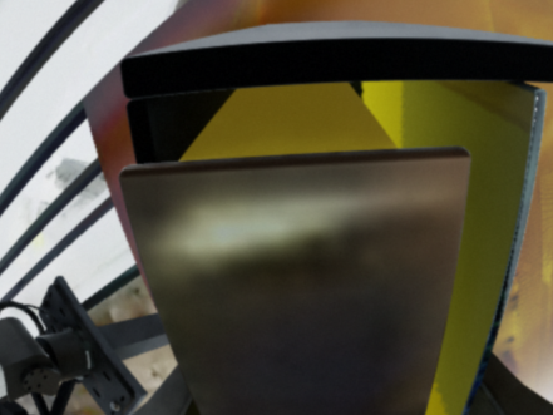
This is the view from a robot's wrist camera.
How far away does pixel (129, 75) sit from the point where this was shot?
Approximately 0.045 meters.
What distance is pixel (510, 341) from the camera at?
0.294 meters or so.
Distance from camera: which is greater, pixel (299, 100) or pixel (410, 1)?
Pixel (410, 1), it's more distant.
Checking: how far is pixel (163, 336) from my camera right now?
About 0.610 meters from the camera.
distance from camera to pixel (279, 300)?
The depth is 0.047 meters.
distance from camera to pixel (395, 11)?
Its depth is about 0.349 meters.
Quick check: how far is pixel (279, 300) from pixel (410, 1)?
Roughly 0.390 meters.
